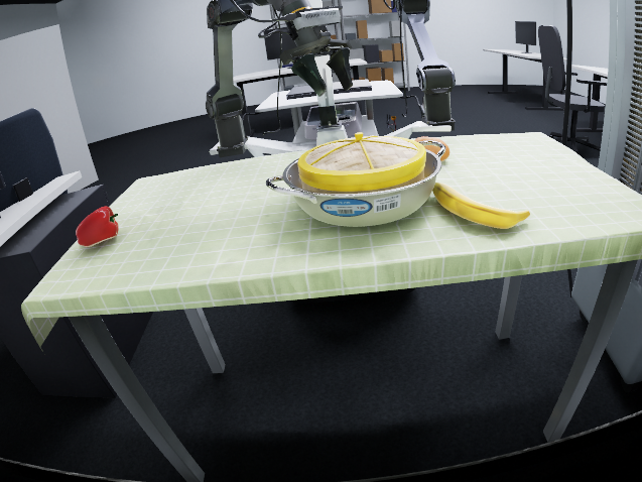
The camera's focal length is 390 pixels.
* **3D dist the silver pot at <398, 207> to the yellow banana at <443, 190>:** 4.0 inches.
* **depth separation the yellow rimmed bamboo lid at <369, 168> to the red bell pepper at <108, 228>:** 4.5 inches.
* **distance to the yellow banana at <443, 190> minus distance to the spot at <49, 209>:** -25.7 inches.
